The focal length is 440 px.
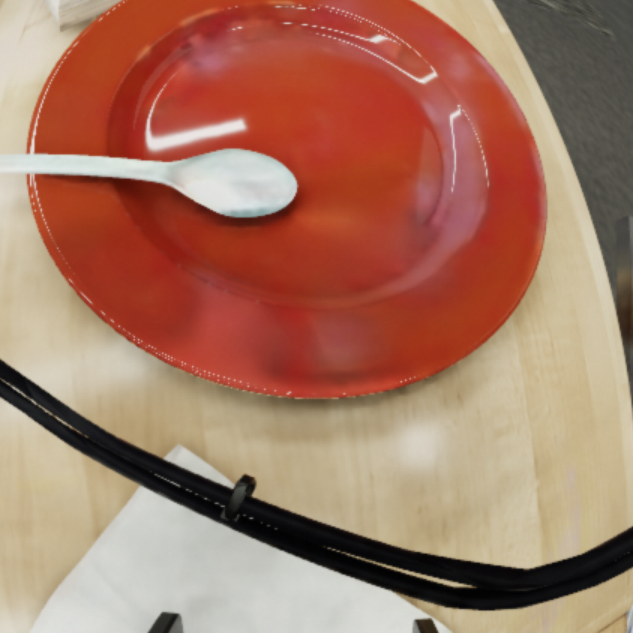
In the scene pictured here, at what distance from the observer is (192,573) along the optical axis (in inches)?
5.86

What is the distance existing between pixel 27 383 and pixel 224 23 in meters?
0.215

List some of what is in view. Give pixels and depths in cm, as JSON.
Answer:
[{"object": "white spoon", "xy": [272, 182], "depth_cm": 19.1}]

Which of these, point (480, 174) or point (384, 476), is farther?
point (480, 174)

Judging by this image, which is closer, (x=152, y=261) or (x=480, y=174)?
(x=152, y=261)

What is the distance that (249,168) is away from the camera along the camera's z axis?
0.623ft

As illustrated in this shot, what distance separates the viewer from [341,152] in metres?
0.206

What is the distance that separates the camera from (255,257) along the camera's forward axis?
0.608 feet

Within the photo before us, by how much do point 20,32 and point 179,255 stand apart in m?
0.203

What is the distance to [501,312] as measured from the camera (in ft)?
0.594

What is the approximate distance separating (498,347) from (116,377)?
7.04 inches

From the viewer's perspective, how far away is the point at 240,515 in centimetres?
8.8

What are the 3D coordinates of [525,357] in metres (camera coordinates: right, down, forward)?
(0.109, 0.020, 0.210)

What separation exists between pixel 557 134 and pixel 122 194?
11.08 inches

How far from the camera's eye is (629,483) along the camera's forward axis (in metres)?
0.211

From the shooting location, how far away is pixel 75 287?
0.467 ft

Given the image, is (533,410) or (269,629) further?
(533,410)

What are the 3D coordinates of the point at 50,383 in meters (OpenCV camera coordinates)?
(-0.110, 0.026, 0.156)
